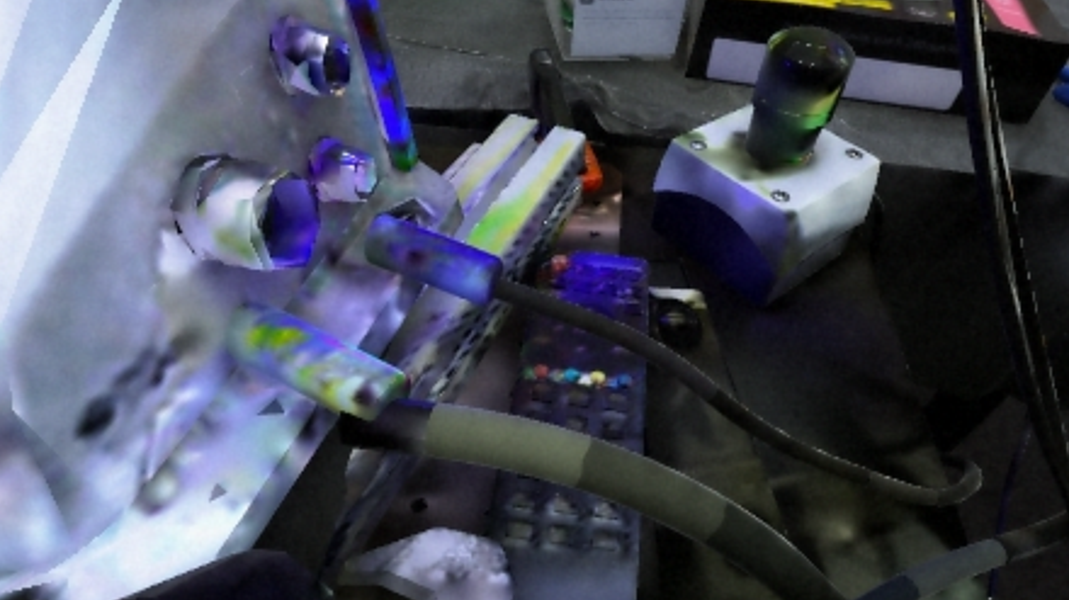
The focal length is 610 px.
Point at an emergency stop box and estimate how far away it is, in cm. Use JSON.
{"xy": [747, 227], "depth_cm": 27.6}
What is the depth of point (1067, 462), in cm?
16.5
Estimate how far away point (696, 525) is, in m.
0.145
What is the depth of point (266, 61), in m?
0.135
